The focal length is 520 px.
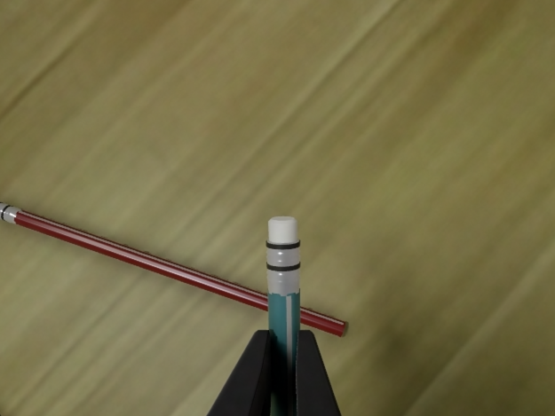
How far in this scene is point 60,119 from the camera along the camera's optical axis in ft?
0.904

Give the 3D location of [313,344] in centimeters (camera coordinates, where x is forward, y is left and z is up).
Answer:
(11.3, -0.8, -3.0)

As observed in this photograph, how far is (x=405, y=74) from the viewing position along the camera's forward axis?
0.266 metres

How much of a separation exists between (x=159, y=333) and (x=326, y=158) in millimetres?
118

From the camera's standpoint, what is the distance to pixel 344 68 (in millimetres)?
269

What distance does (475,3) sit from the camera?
0.270 meters

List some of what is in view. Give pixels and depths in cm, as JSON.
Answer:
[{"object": "red pencil", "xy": [45, 229], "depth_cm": 25.8}]

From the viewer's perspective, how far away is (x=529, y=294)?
0.242 meters

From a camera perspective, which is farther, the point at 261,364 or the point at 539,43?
the point at 539,43

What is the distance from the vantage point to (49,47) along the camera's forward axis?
283 mm

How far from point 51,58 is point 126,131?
56 mm

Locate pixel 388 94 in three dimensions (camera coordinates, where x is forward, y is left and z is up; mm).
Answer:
(265, -57, 57)

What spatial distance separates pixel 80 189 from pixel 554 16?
257 mm

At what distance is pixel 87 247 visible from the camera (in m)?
0.256

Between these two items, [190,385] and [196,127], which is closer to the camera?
[190,385]

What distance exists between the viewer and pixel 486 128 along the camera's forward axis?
0.258 m

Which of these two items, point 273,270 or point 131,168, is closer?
point 273,270

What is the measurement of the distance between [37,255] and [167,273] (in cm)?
6.7
